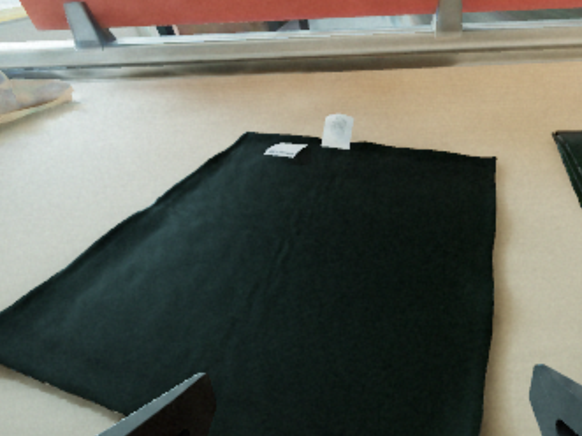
Is pixel (433, 406) nearer to the camera than pixel (359, 241), or the other way round?
pixel (433, 406)

Is pixel (55, 148) nearer to the camera than pixel (20, 327), or the other way round?
pixel (20, 327)

Is pixel (440, 4) nearer to the camera than pixel (217, 234), or the other way round?
pixel (217, 234)

Pixel (433, 406) and pixel (217, 234): distance?
211mm

In the actual world, pixel (20, 327) is how far from pixel (58, 143)?
334mm

What's the distance to pixel (58, 143) from the camera position?
529mm

